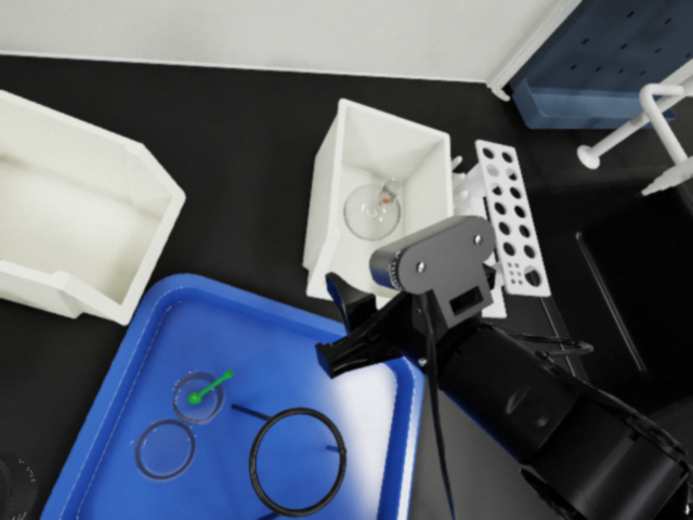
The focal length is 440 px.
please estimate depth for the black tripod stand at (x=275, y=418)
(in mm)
361
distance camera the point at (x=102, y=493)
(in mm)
401
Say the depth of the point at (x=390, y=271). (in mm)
252
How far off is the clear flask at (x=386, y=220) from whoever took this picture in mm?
558
